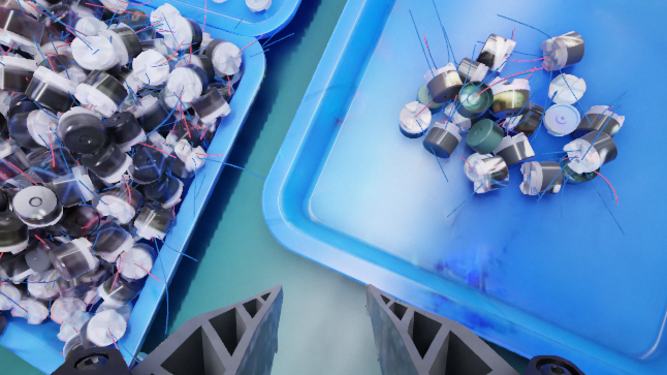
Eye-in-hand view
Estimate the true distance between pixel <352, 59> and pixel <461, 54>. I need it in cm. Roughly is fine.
approx 8 cm
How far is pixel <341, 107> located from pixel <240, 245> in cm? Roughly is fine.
Around 12 cm, point to point.
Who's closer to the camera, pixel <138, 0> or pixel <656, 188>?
I'd say pixel <656, 188>.
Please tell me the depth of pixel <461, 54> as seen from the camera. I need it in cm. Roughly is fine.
Around 25 cm.
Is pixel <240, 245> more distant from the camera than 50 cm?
no
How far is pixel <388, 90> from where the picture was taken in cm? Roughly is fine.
That's 25 cm.
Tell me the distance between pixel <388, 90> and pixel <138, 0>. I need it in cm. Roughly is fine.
Looks like 20 cm.
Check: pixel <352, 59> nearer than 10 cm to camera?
no
